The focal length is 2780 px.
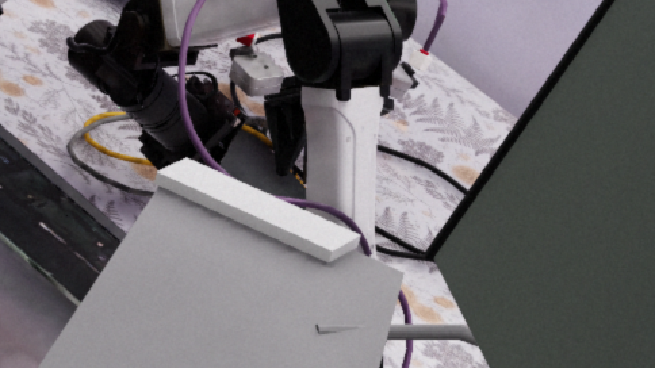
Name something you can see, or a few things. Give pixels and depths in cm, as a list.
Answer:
- grey ethernet cable [146,192]: 283.5 cm
- white rectangular bar [320,236]: 211.4 cm
- yellow ethernet cable [89,140]: 290.3 cm

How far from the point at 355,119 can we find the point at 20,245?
1.313ft

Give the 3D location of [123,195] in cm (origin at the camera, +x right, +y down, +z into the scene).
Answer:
(-20.9, 1.2, 285.4)

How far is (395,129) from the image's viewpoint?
10.484 feet

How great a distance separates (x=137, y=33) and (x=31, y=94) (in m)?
0.329

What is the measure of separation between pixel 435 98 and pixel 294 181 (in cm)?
39.5

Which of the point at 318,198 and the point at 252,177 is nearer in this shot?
the point at 318,198

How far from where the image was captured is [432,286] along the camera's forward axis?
9.605 ft

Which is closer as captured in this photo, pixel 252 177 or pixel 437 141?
pixel 252 177

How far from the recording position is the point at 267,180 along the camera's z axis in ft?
9.625

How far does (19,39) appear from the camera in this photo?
305.0 cm

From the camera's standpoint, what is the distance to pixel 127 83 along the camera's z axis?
106.67 inches

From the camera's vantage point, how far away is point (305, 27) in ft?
8.167

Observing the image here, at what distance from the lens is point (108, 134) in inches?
116.02

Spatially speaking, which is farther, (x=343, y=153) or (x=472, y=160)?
(x=472, y=160)

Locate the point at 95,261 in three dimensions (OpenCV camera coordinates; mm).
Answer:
(-228, 76, 2733)

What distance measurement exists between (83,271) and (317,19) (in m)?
0.400

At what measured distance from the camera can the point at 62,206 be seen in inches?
110.23
